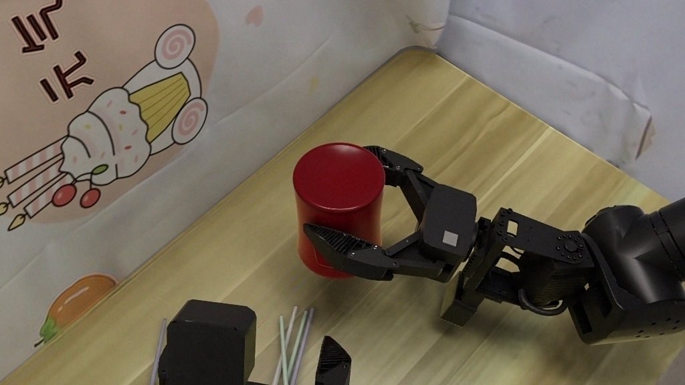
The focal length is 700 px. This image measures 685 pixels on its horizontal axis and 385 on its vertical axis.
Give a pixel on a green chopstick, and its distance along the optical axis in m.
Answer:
[284,361], 0.788 m

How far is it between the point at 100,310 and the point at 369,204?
38.6cm

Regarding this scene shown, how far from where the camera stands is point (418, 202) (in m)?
0.716

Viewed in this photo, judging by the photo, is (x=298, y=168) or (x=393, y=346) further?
(x=393, y=346)

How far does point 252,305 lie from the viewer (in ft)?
2.758

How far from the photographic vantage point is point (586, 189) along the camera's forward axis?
0.929 m

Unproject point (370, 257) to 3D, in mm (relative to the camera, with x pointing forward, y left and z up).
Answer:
(654, -26, -61)

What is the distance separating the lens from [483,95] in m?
1.019

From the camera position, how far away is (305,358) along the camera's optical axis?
0.804 meters

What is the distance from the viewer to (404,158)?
73.6cm

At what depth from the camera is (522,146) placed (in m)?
0.968

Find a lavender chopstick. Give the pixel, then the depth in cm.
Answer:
[153,377], 78.7 cm

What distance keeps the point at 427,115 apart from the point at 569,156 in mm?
203

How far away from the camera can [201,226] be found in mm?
900

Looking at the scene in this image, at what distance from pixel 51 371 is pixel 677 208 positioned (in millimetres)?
697

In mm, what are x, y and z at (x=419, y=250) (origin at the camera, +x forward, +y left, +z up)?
(674, -75, -57)

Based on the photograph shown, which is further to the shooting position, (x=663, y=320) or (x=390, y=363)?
(x=390, y=363)

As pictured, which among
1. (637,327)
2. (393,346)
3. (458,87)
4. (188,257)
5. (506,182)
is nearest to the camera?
(637,327)

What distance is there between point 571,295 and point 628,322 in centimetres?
6.4
